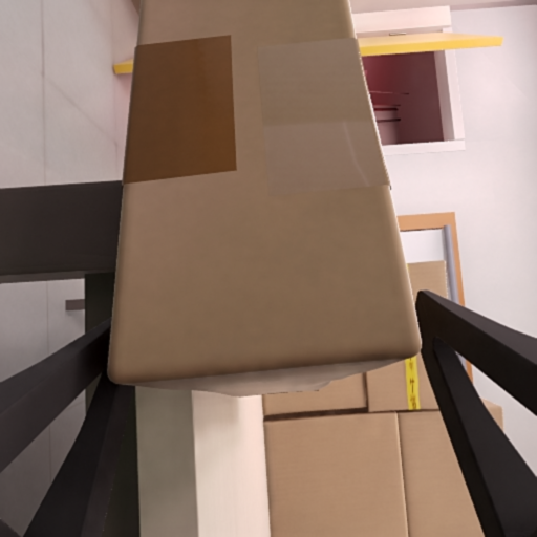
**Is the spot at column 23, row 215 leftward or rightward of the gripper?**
left

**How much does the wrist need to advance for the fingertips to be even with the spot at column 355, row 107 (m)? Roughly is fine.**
0.02 m

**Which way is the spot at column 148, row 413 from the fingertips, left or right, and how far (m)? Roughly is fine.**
0.05 m left

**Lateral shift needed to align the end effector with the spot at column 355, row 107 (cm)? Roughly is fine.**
2 cm right

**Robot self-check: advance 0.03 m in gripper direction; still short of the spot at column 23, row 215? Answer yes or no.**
yes

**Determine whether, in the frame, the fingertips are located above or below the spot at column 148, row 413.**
above

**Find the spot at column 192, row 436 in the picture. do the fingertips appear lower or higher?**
higher

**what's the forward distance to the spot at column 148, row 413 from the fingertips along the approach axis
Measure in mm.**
6 mm

